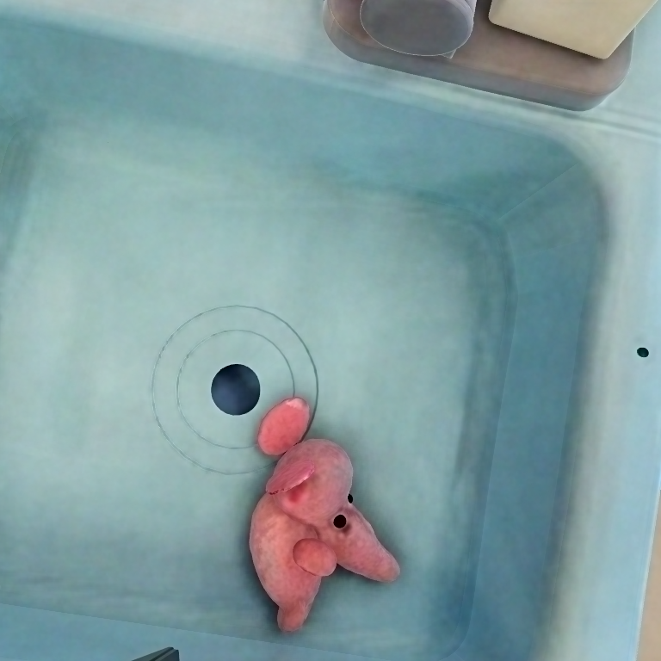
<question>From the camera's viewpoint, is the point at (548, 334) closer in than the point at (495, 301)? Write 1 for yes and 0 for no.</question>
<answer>1</answer>
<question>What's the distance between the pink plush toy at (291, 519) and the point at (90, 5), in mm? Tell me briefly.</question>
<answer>Somewhere around 163 mm.</answer>
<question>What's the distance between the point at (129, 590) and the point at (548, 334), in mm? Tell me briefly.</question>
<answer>Close to 166 mm.</answer>
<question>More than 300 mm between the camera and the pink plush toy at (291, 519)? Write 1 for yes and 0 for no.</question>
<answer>0</answer>
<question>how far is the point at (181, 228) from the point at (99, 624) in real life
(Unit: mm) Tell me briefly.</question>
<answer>About 135 mm apart.</answer>
